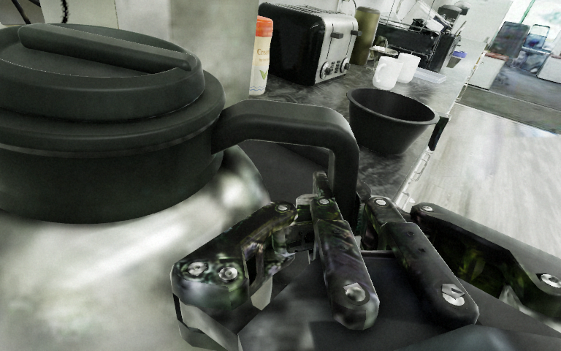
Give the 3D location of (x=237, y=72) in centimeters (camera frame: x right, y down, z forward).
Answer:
(-6.2, -15.0, 41.0)

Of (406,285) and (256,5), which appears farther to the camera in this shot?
(256,5)

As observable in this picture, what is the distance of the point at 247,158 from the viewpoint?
0.557 feet

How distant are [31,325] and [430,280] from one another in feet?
0.411

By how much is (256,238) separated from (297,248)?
0.095ft

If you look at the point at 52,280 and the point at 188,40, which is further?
the point at 188,40

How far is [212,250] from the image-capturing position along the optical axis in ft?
0.307

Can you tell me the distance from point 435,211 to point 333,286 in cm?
6.9

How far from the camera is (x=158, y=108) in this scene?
0.099 metres

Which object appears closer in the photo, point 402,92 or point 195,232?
point 195,232

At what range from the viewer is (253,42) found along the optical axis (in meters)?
0.409

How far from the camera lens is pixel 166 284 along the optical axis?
105 millimetres

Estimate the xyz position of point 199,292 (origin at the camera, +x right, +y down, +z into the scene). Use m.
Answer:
(-0.023, 0.033, 0.081)

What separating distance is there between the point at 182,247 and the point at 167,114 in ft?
0.166

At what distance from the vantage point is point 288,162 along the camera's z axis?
452mm

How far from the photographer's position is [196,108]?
0.363 feet

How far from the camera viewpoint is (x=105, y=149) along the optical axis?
0.087 meters
